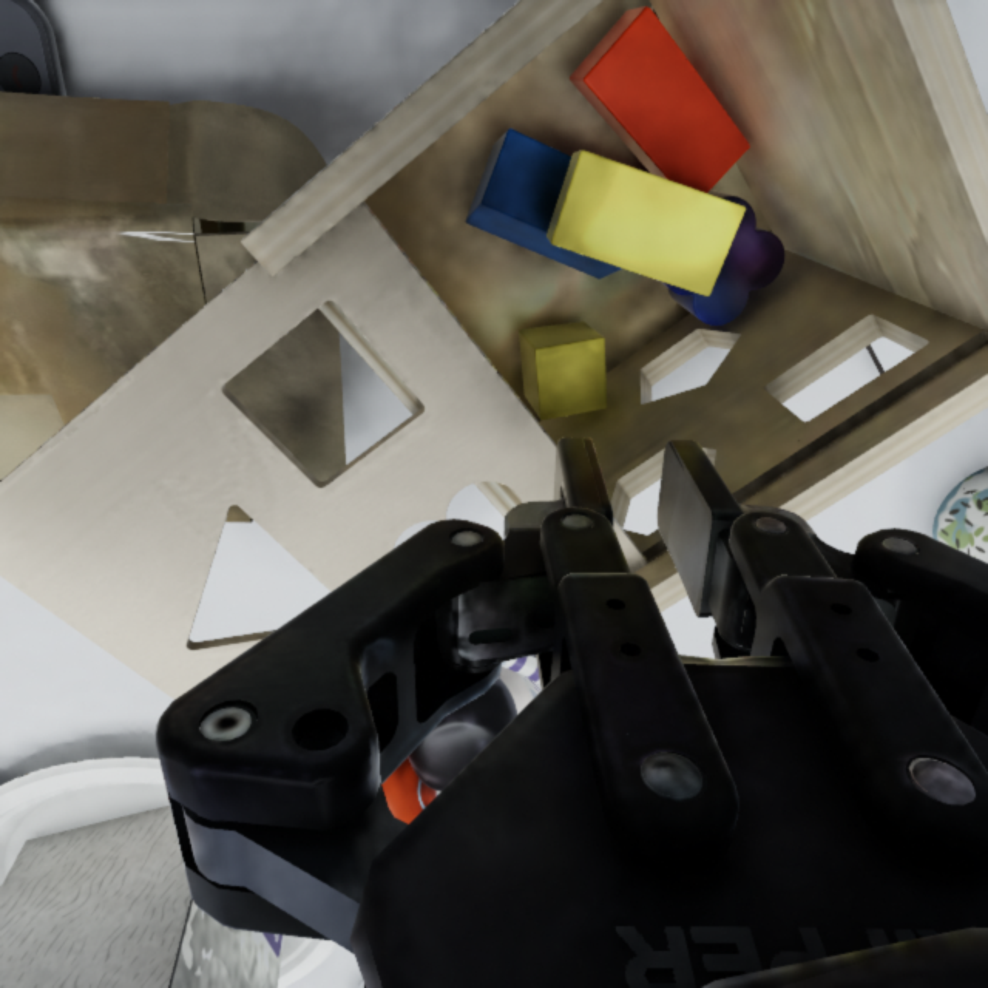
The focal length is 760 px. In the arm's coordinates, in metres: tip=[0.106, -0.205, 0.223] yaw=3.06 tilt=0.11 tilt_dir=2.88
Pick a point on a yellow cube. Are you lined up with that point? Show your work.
Yellow cube: pixel (561, 377)
Spot straight below the gripper: (525, 307)
Error right in the image ≈ 0.011 m
Error up in the image ≈ -0.018 m
Image right, in the arm's axes = (cos(yaw), sin(yaw)) = (cos(3.06), sin(3.06)) = (-0.997, 0.082)
Image up, in the arm's axes = (-sin(yaw), cos(yaw)) = (-0.082, -0.997)
Move = error right × image right + error up × image up = 0.011 × (-0.997, 0.082) + (-0.018) × (-0.082, -0.997) = (-0.009, 0.019) m
New position = tip + move = (0.106, -0.205) + (-0.009, 0.019) = (0.097, -0.186) m
Length of the move = √((-0.009)² + 0.019²) = 0.021 m
Lined up (within 0.02 m)? 0.021 ≥ 0.02, so no
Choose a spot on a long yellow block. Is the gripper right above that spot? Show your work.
Long yellow block: pixel (607, 218)
Spot straight below the gripper: (525, 307)
Error right in the image ≈ 0.017 m
Error up in the image ≈ 0.042 m
Image right, in the arm's axes = (cos(yaw), sin(yaw)) = (cos(3.06), sin(3.06)) = (-0.997, 0.082)
Image up, in the arm's axes = (-sin(yaw), cos(yaw)) = (-0.082, -0.997)
Move = error right × image right + error up × image up = 0.017 × (-0.997, 0.082) + 0.042 × (-0.082, -0.997) = (-0.020, -0.040) m
New position = tip + move = (0.106, -0.205) + (-0.020, -0.040) = (0.086, -0.245) m
Length of the move = √((-0.020)² + (-0.040)²) = 0.045 m
Lined up (within 0.02 m)? 0.045 ≥ 0.02, so no
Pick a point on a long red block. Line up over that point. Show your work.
Long red block: pixel (625, 74)
Spot straight below the gripper: (525, 307)
Error right in the image ≈ 0.025 m
Error up in the image ≈ 0.082 m
Image right, in the arm's axes = (cos(yaw), sin(yaw)) = (cos(3.06), sin(3.06)) = (-0.997, 0.082)
Image up, in the arm's axes = (-sin(yaw), cos(yaw)) = (-0.082, -0.997)
Move = error right × image right + error up × image up = 0.025 × (-0.997, 0.082) + 0.082 × (-0.082, -0.997) = (-0.032, -0.080) m
New position = tip + move = (0.106, -0.205) + (-0.032, -0.080) = (0.074, -0.285) m
Length of the move = √((-0.032)² + (-0.080)²) = 0.086 m
Lined up already (within 0.02 m)? 0.086 ≥ 0.02, so no
